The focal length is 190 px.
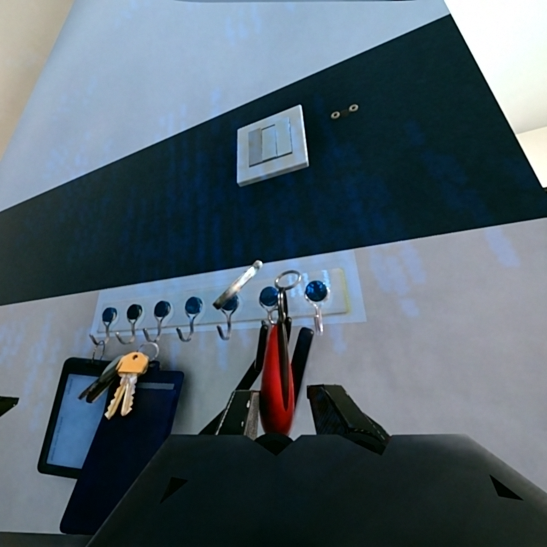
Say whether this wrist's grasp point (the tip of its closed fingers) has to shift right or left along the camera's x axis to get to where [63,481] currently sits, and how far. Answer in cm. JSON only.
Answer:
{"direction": "left", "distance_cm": 23.4}

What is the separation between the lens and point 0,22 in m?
0.629

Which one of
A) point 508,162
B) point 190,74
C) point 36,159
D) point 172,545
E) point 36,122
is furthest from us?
point 36,122

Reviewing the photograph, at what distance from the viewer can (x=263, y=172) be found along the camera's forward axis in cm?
22.3

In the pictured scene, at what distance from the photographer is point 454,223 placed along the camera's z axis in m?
0.155

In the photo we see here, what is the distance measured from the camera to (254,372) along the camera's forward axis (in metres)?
0.119

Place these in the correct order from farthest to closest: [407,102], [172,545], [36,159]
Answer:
[36,159] > [407,102] > [172,545]

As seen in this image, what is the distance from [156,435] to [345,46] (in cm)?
47.1

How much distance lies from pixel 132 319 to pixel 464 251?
1.090ft

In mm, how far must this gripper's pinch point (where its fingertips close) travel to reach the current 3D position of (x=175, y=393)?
136

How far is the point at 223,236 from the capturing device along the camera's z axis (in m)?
0.229

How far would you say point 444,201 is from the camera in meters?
0.162

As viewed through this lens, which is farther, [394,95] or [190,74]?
[190,74]

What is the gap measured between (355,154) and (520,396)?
22.5 cm

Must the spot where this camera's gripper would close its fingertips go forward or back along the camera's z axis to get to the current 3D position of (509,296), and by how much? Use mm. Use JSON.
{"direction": "forward", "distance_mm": 38}

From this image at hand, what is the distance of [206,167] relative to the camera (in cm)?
27.1

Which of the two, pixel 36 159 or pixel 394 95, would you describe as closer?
pixel 394 95

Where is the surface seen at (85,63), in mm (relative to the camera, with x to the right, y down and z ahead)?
(-548, -612, 565)

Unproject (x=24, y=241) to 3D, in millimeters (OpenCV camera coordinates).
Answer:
(-505, -66, 393)

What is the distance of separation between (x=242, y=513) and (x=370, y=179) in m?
0.226

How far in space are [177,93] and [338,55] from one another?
0.282 m

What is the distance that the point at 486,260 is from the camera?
14.2cm

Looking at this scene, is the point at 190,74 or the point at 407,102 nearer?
the point at 407,102

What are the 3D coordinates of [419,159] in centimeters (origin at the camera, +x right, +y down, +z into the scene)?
(13.4, -10.5, 17.8)

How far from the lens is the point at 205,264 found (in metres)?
0.226

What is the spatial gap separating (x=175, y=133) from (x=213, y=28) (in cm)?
24.7

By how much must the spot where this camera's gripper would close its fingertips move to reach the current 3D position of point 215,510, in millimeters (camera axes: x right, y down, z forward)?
(-9, -42, -82)
